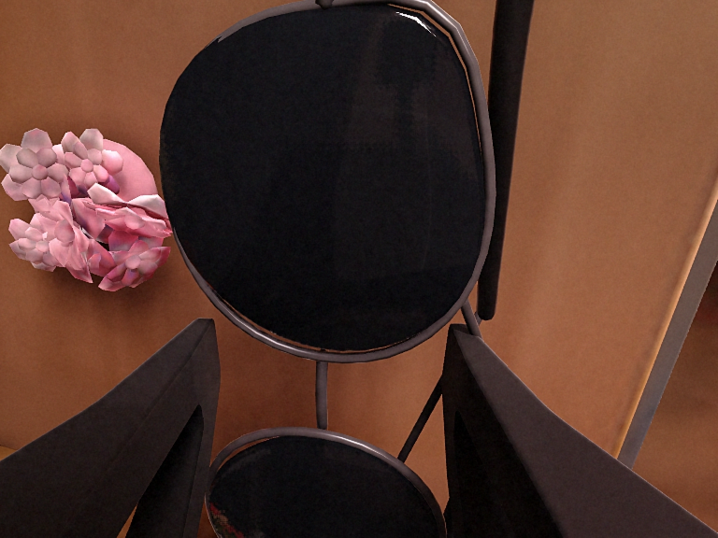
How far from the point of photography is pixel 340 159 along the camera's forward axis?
0.089 metres

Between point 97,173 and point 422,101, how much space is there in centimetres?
10.1

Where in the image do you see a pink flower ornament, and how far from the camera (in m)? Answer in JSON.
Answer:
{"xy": [79, 183], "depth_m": 0.162}

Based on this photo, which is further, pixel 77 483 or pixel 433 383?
pixel 433 383

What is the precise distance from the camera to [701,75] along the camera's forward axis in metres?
0.141

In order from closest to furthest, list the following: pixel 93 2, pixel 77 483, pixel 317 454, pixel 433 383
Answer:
pixel 77 483 < pixel 317 454 < pixel 93 2 < pixel 433 383

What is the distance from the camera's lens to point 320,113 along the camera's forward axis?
0.087m

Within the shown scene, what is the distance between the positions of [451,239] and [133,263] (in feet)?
0.345

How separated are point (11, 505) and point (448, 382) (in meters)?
0.071

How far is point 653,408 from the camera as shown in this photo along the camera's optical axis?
0.213m

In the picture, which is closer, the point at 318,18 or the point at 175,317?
the point at 318,18

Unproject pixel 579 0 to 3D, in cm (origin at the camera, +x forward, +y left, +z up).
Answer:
(13.9, -4.4, 5.4)

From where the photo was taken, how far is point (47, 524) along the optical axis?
2.36 inches

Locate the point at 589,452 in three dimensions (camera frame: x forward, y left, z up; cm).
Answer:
(7.5, -2.5, -2.0)

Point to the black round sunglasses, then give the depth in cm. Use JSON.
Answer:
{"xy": [333, 122], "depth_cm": 8.7}

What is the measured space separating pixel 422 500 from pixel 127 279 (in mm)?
97

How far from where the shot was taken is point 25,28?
168 mm

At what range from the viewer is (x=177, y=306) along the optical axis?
203 millimetres

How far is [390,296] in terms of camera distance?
0.098 metres
